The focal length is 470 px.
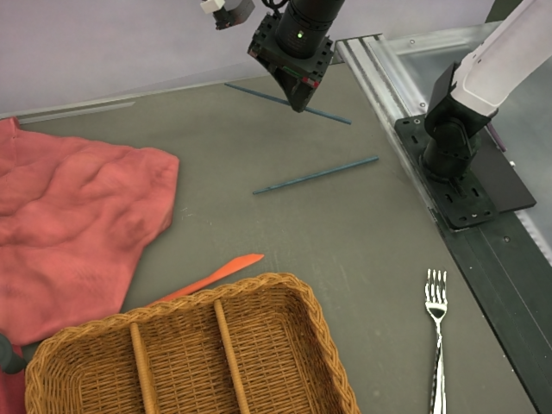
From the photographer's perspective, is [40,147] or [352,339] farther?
[40,147]

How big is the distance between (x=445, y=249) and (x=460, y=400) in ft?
0.62

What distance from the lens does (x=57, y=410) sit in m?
0.47

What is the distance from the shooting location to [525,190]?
2.163 ft

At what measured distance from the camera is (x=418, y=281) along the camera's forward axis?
1.940 feet

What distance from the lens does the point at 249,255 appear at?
0.60 metres

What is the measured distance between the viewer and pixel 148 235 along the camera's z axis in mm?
597

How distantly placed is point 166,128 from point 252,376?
393mm

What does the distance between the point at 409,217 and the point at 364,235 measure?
0.07 meters

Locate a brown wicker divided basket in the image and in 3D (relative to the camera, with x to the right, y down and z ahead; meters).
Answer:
[327,369], at (0.052, 0.166, 0.478)

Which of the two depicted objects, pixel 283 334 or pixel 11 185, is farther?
pixel 11 185

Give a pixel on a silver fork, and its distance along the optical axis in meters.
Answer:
[438,314], 0.561 meters

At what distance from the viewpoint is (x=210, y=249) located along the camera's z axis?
606mm

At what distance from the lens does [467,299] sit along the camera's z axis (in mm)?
580

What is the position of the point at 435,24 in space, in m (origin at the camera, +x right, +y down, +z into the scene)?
(0.299, -0.342, 0.881)

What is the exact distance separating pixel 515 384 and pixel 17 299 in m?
0.56

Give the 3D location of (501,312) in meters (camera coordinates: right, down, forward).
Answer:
(0.274, 0.128, 0.570)

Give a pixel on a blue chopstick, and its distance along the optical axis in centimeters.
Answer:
[370,160], 69.0 centimeters

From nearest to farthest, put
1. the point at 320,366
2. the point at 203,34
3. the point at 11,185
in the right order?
the point at 320,366
the point at 11,185
the point at 203,34

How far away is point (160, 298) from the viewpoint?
0.57 m
